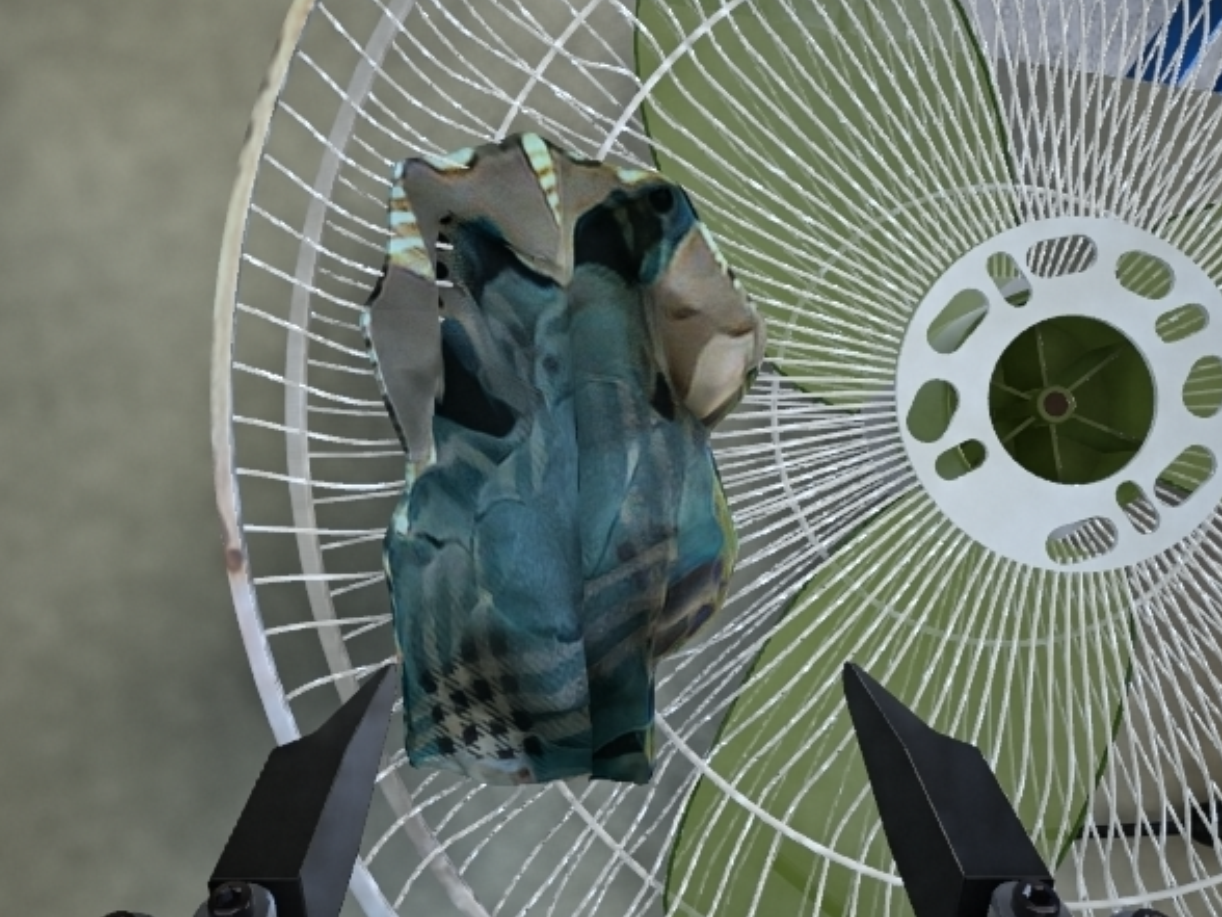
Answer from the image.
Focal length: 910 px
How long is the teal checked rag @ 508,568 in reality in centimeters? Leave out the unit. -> 16.6
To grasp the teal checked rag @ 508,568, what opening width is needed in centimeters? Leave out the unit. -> 8.3
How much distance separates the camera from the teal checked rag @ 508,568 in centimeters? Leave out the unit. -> 22.4
